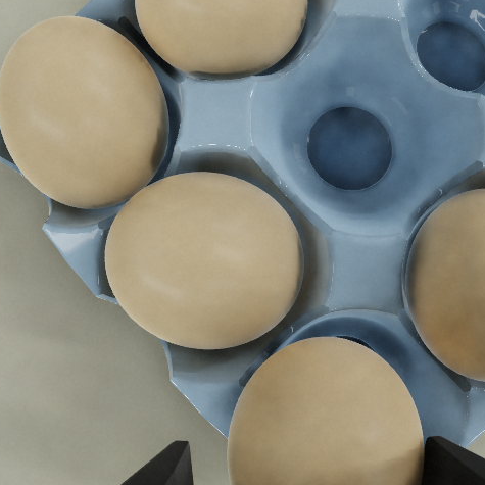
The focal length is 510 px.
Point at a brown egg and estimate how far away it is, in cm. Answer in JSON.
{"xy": [292, 422], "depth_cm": 8.6}
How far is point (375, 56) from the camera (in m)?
0.118
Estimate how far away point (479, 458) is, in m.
0.077
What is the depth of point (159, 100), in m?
0.111
